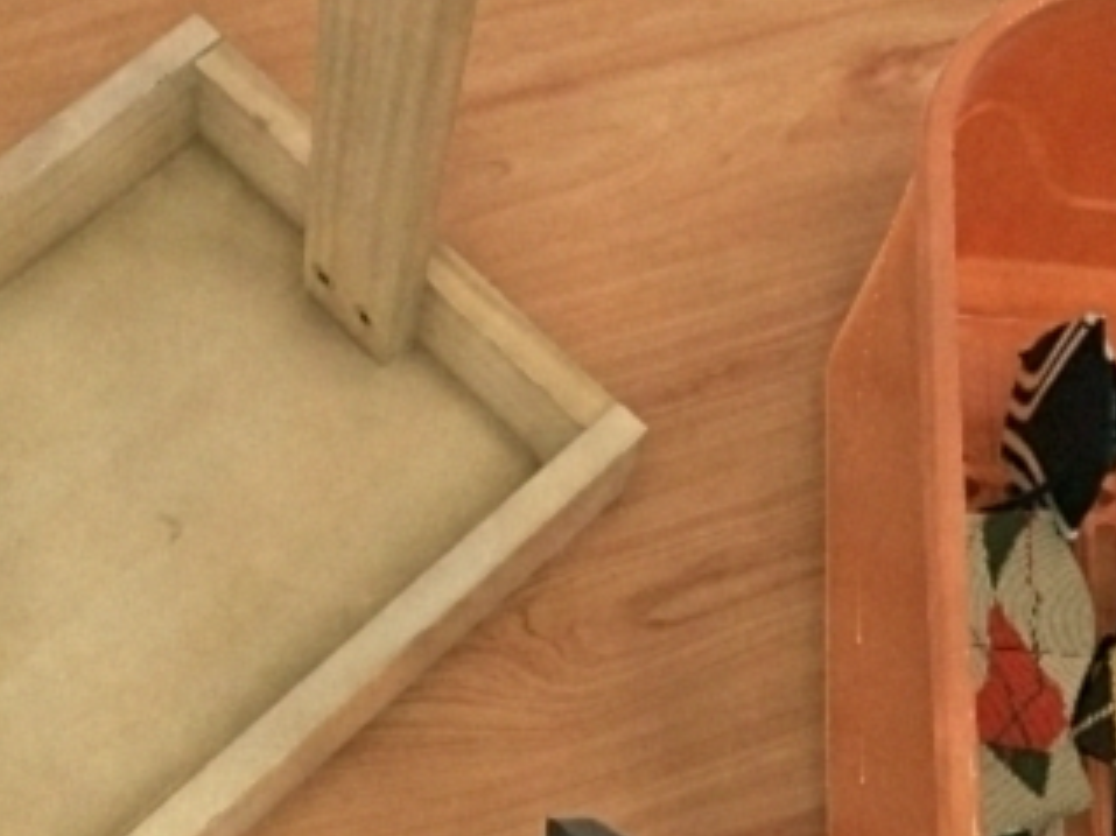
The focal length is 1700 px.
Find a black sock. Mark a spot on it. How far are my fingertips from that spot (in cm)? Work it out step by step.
Where the fingertips would meet: pixel (246, 821), depth ≈ 14.0 cm
Black sock: pixel (1065, 466), depth ≈ 58.3 cm
Forward = object depth − fingertip depth = 58.3 − 14.0 = 44.3 cm
Right of the fingertips ≈ 25.4 cm
Down from the fingertips ≈ -6.4 cm
Straight-line distance = √(forward² + right² + down²) = √(44.3² + 25.4² + (-6.4)²) = 51.5 cm
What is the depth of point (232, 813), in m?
0.552
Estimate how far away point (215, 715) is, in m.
0.600
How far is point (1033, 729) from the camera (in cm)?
57.9
